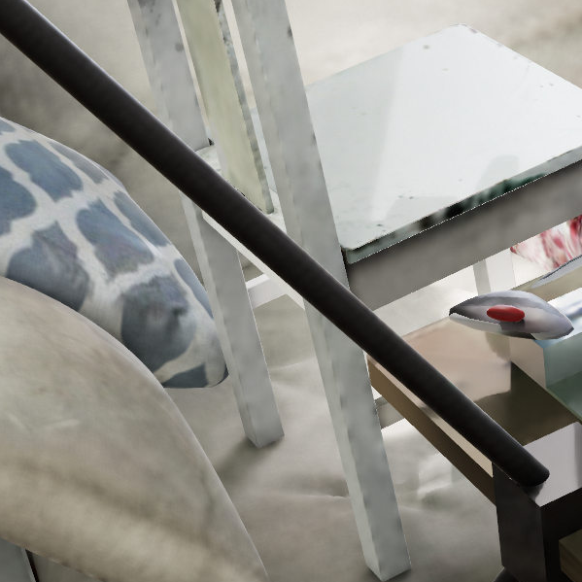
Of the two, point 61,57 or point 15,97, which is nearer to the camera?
point 61,57

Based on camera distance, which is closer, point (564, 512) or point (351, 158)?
point (564, 512)

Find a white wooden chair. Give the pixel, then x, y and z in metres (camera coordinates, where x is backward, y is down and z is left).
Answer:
(541, 150), at (-1.493, -0.109, -0.193)

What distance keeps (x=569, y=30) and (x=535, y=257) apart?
0.292 metres

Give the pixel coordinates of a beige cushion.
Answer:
(97, 470)

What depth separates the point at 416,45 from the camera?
1689 millimetres

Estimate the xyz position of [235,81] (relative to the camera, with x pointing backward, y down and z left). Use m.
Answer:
(-1.429, -0.155, 0.041)

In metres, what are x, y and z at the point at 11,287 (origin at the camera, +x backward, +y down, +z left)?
(-1.640, -0.003, 0.237)

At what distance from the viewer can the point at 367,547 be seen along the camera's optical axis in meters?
1.579

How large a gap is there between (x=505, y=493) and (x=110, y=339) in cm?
63.0

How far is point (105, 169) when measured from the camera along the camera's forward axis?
6.416ft

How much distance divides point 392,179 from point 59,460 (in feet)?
1.094

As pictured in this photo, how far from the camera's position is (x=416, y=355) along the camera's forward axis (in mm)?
1013

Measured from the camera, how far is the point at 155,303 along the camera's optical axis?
1.735 m

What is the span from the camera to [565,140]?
4.914 ft

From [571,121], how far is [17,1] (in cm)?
78.2

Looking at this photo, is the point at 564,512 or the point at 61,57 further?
the point at 564,512

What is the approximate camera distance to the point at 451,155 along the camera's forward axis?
151.3 cm

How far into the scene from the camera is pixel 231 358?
1.719 meters
